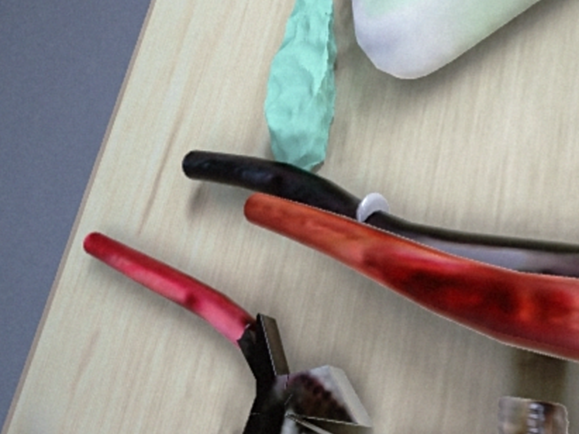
Operator: Tell me whether the red pliers located at column 320, row 392 is closer to the camera than the point at column 324, row 128. Write 1 for yes and 0 for no.
Robot: 1
Operator: Give me the range from the camera to the point at column 261, row 109. Answer in a sentence.
Robot: The depth is 9.2 in.
Operator: Of the point at column 395, row 164 and the point at column 531, row 151, which lies nearer to the camera? Answer in a sentence.
Robot: That's the point at column 531, row 151.
